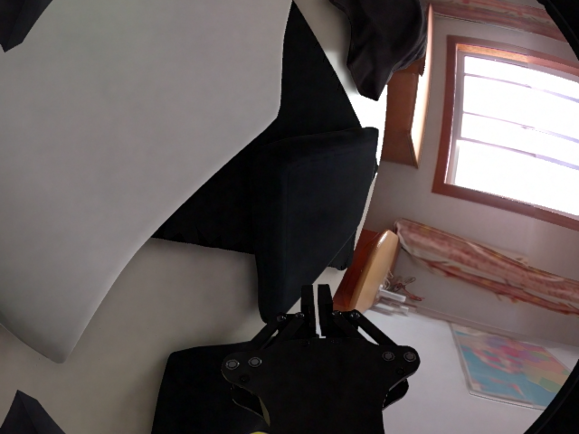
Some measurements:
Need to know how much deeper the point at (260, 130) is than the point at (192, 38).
2.5 inches.
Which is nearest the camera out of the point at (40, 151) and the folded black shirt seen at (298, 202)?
The point at (40, 151).
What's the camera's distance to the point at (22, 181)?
2.6 inches.
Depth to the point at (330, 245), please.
12.8 inches.
